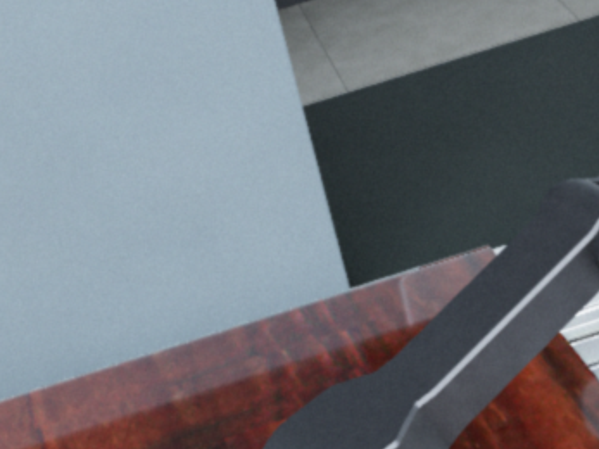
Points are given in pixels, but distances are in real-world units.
range the spot at (226, 353) to the spot at (353, 132):
52 cm.
the spot at (50, 342) observed depth:
139 cm.
camera range to the spot at (226, 353):
137 cm.
depth to the spot at (353, 313):
138 cm.
